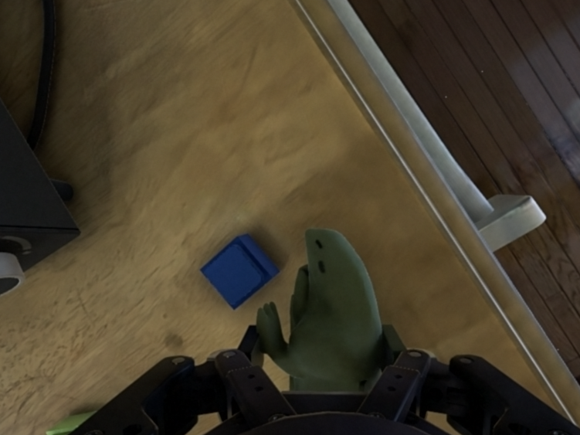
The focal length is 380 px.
Q1. Measured side to side, is the blue toy brick located at column 231, row 278 larger than 0.7 inches? (Y/N)
A1. Y

Q2. Quick one: depth of the green toy dinosaur?
A2. 6.9 inches

Q3. Estimate, in the real 3D scene, the distance from the blue toy brick located at column 231, row 278 to the green toy dinosaur located at column 344, row 304.
A3. 3.0 inches

Q4. Please tell me the depth of the blue toy brick located at column 231, row 278 as seen from the camera.
A4. 8.7 inches

